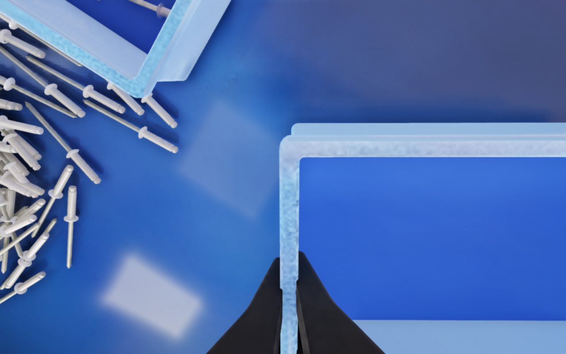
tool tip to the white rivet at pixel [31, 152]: 12.7 centimeters
